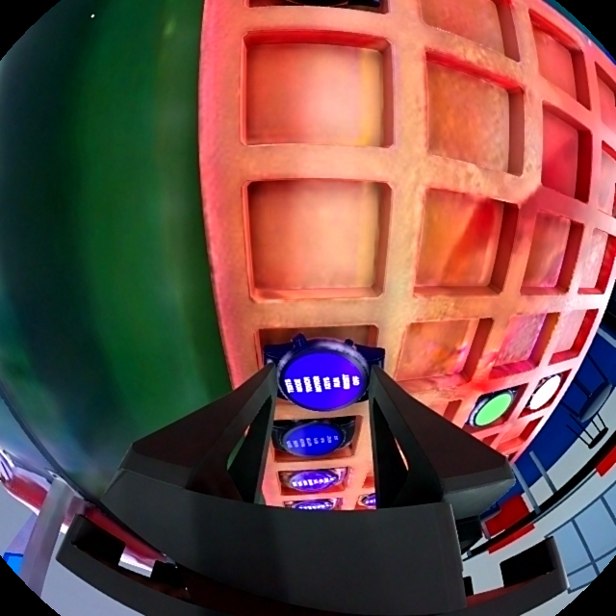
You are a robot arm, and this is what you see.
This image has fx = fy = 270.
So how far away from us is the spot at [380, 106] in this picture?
approximately 3.4 inches

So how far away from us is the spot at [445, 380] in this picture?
approximately 5.9 inches

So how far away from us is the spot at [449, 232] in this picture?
approximately 4.5 inches

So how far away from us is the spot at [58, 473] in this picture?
approximately 9.8 inches

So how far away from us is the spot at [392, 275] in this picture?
approximately 4.3 inches

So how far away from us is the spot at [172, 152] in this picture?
approximately 4.2 inches

